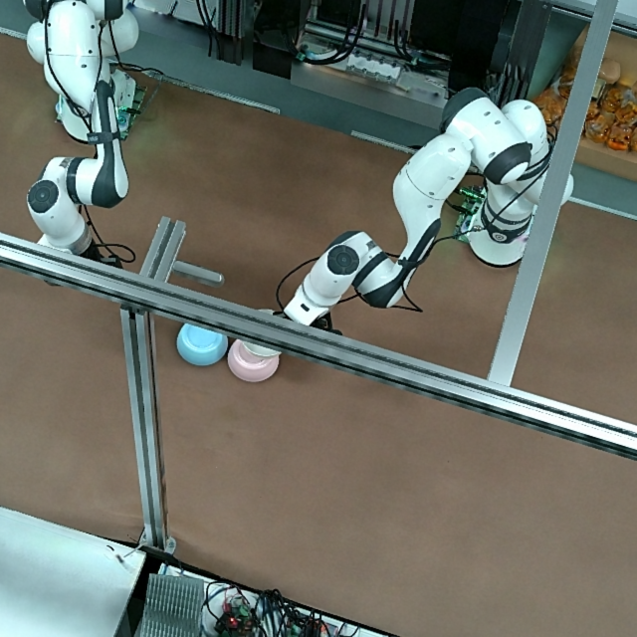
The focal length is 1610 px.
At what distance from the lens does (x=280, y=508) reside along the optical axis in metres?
3.59

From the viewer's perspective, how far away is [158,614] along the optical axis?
3.35 meters

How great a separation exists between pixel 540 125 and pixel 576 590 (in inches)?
40.29

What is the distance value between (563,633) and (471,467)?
0.43 m

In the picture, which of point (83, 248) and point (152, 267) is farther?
point (83, 248)

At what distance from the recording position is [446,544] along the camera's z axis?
357.1cm

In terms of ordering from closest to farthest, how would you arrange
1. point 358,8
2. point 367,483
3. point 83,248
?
point 83,248 → point 367,483 → point 358,8

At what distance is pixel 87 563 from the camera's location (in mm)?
3509

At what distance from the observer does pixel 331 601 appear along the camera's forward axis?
3496 mm

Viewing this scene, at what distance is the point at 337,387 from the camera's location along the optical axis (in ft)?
12.25

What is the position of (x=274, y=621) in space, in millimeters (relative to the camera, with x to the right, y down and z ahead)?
(-96, 654, 3473)

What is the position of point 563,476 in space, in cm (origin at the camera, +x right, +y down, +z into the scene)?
(55.9, 35.9, 366.4)

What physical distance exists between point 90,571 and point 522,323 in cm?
139.0

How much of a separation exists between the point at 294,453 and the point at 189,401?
0.888ft

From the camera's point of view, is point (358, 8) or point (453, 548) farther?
point (358, 8)

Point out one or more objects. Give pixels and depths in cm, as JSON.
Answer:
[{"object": "circuit board", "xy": [240, 629], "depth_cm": 345.4}]

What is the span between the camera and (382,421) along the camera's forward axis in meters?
3.70

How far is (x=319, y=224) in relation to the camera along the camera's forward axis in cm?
393.5
